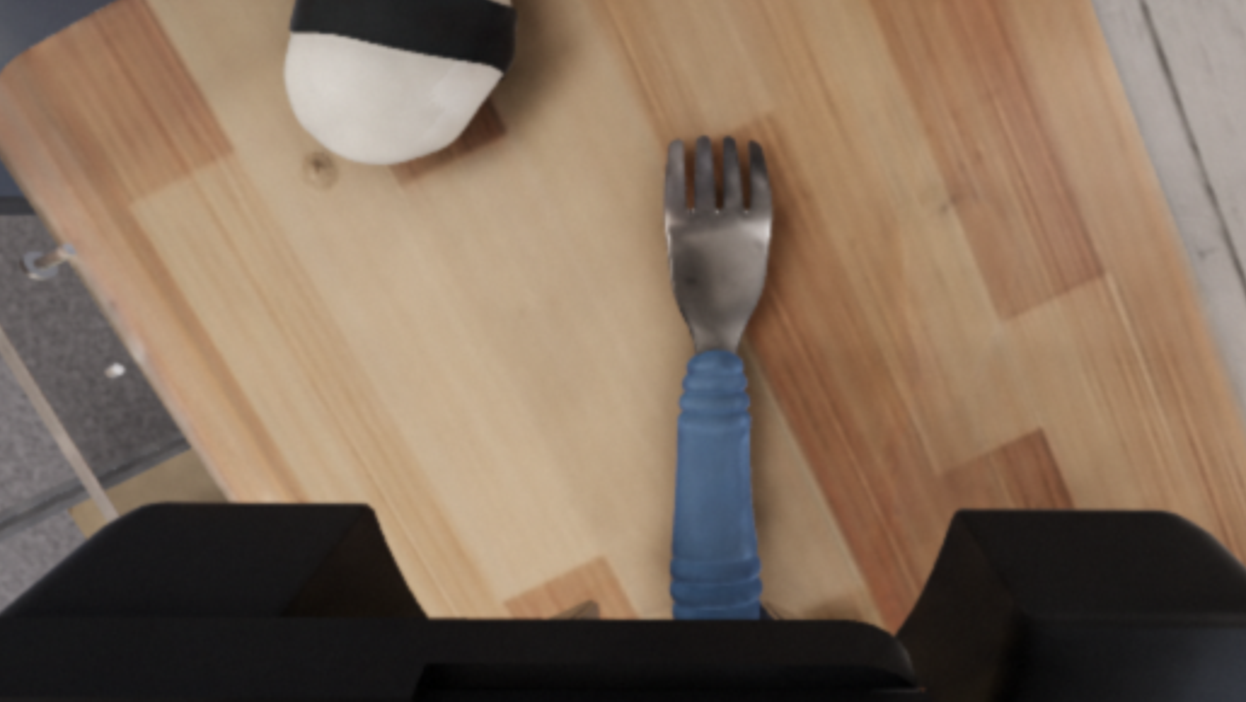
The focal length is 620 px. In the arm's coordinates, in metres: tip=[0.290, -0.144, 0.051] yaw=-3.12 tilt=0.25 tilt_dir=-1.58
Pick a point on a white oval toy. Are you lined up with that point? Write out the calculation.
White oval toy: at (429, 59)
Where the gripper would land: (679, 604)
Error right in the picture ~ -0.049 m
Error up in the picture ~ 0.124 m
Picture right, in the arm's axes = (cos(yaw), sin(yaw)) = (cos(-3.12), sin(-3.12)) = (-1.000, -0.022)
Picture up, in the arm's axes = (-sin(yaw), cos(yaw)) = (0.022, -1.000)
Move = error right * picture right + error up * picture up = -0.049 * (-1.000, -0.022) + 0.124 * (0.022, -1.000) = (0.052, -0.123) m
New position = tip + move = (0.290, -0.144) + (0.052, -0.123) = (0.342, -0.267) m
Length of the move = sqrt(0.052**2 + (-0.123)**2) = 0.134 m
Lined up (within 0.02 m)? 0.134 >= 0.02, so no
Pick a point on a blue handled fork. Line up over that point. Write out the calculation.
Blue handled fork: at (700, 243)
Where the gripper would land: (679, 604)
Error right in the picture ~ 0.004 m
Error up in the picture ~ 0.088 m
Picture right, in the arm's axes = (cos(yaw), sin(yaw)) = (cos(-3.12), sin(-3.12)) = (-1.000, -0.022)
Picture up, in the arm's axes = (-sin(yaw), cos(yaw)) = (0.022, -1.000)
Move = error right * picture right + error up * picture up = 0.004 * (-1.000, -0.022) + 0.088 * (0.022, -1.000) = (-0.002, -0.088) m
New position = tip + move = (0.290, -0.144) + (-0.002, -0.088) = (0.288, -0.232) m
Length of the move = sqrt((-0.002)**2 + (-0.088)**2) = 0.088 m
Lined up before the move (within 0.02 m)? 0.088 >= 0.02, so no
